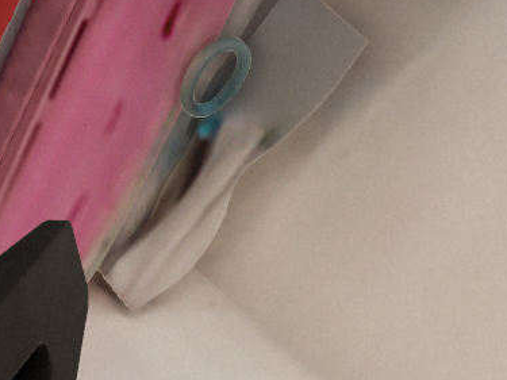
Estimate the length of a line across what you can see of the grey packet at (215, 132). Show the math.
Real span ≈ 15.8 cm
Opposite edges: (102, 276), (321, 1)
Apparent span = √((321 − 102)² + (276 − 1)²) = 352 px
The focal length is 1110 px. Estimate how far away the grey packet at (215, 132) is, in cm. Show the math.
Distance from the camera = focal length × real span / apparent span = 1110 × 15.8 / 352 = 49.8 cm
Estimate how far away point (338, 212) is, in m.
0.51
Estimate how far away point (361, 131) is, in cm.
50.4
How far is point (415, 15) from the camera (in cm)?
48.5
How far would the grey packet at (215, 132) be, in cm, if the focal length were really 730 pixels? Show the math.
Distance from the camera = focal length × real span / apparent span = 730 × 15.8 / 352 = 32.8 cm
